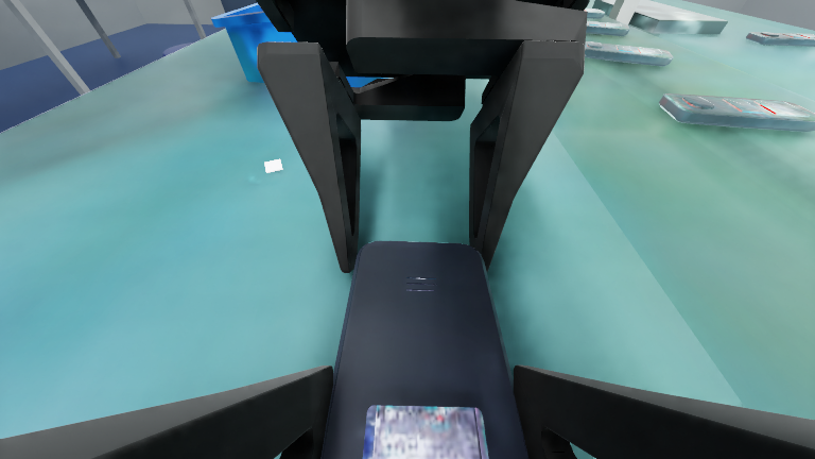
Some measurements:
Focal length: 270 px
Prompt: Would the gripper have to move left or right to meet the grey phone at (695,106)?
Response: right

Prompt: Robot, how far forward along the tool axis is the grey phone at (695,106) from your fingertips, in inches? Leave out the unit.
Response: 7.1

